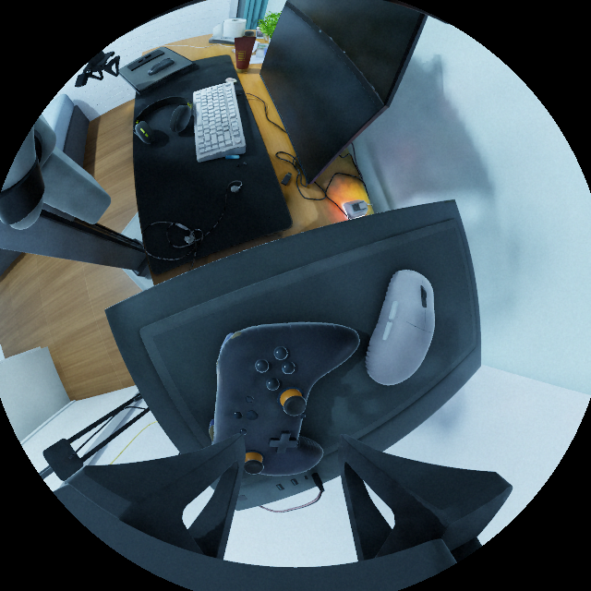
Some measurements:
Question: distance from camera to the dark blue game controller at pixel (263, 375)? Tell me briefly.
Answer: It's 0.131m away.

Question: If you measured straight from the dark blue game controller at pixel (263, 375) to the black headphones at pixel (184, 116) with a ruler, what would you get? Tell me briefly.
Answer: Somewhere around 0.684m.

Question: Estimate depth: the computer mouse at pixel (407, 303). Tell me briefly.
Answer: Somewhere near 0.174m.

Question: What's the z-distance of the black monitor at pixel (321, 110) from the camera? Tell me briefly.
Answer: Approximately 0.350m.

